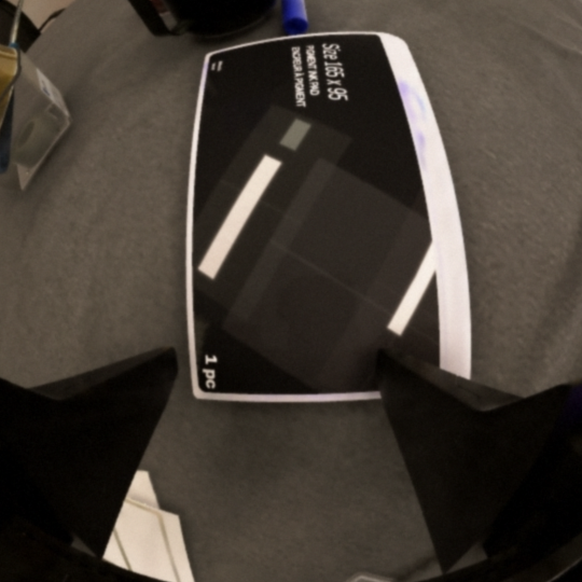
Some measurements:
Is the camera more than 10 in away from the flat rectangular box at [356, 258]? (Y/N)

N

What distance is there between the flat rectangular box at [356, 258] and the clear case at [26, 118]?

Approx. 9.6 in

Tell me the distance between the camera and the clear case at [26, 118].

Approx. 4.5 in

How far off is pixel [438, 151] from pixel [192, 429]?

Approx. 7.2 in

Based on this photo, what's the distance between pixel [80, 79] and pixel [232, 21]?

Approx. 6.9 in

What distance separates pixel [356, 322] from pixel [432, 60]?

Approx. 6.8 in

For my depth test, please say which of pixel [356, 322] and pixel [80, 79] is the farther object.

Pixel [80, 79]

the depth at pixel [379, 293]?

Approx. 4.1 in

